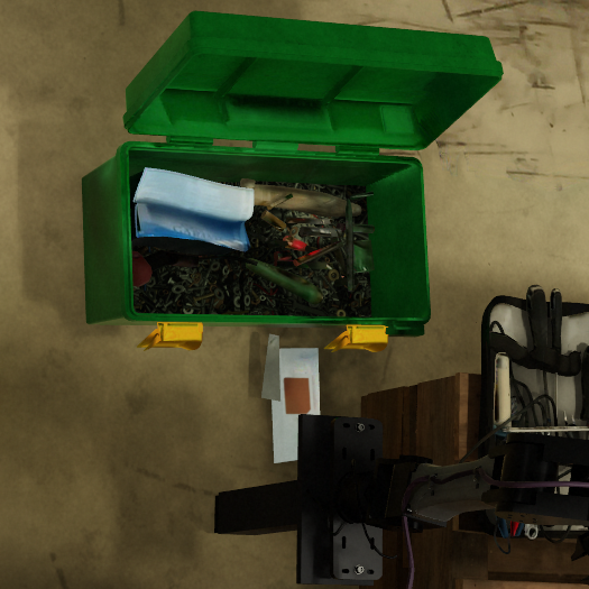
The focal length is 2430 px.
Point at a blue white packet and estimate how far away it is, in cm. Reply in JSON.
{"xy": [185, 218], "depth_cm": 321.4}
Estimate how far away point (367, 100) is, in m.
3.297
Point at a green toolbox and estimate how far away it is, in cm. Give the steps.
Location: (389, 88)
Edge pixels: (88, 173), (425, 203)
Apparent size = sqrt((425 - 88)^2 + (203 - 173)^2) = 338 px
Actual size: about 46.7 cm
Depth = focal length * actual size / apparent size = 2430 * 46.7 / 338 = 335.7 cm
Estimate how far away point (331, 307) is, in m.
3.383
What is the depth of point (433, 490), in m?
2.843
